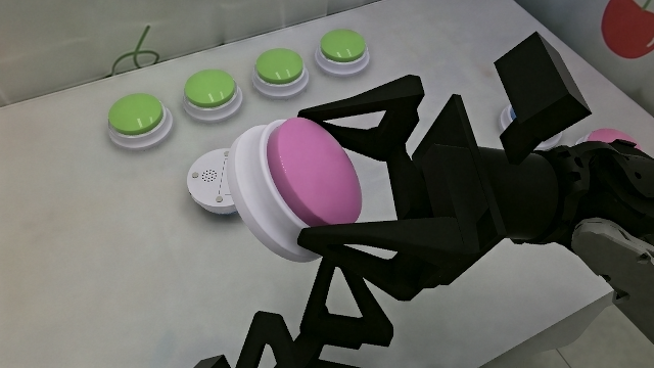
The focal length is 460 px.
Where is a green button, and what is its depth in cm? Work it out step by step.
Pixel: (211, 96)
Edges: (183, 96), (242, 96)
Span in the image = 242 − 183 = 59 px
Physical span ≈ 8.4 cm
Distance from the camera = focal length × physical span / span in the image = 460 × 8.4 / 59 = 65.5 cm
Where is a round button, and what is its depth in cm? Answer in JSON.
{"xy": [266, 170], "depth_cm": 24.1}
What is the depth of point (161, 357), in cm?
48.3
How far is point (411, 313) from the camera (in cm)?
51.6
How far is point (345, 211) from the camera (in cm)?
25.7
